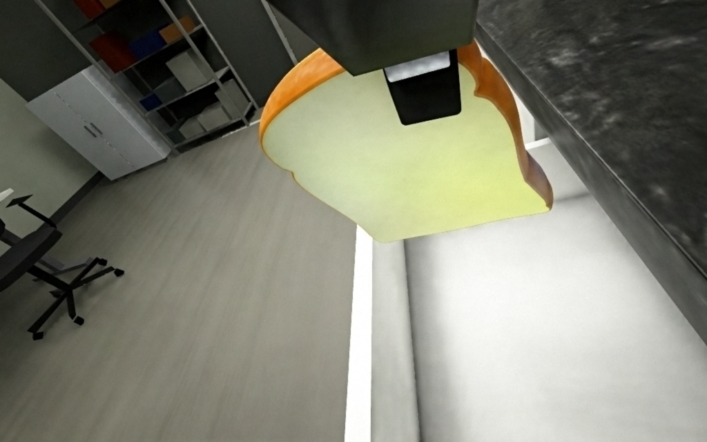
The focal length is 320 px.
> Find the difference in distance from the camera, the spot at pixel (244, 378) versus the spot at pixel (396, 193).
1104 mm.
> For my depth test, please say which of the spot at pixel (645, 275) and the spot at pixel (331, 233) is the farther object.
The spot at pixel (331, 233).
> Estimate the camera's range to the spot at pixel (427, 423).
318 mm.
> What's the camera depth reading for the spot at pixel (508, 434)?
287 mm.
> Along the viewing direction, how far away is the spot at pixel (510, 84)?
418 mm.
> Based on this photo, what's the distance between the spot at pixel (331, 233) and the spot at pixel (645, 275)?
1401 mm.
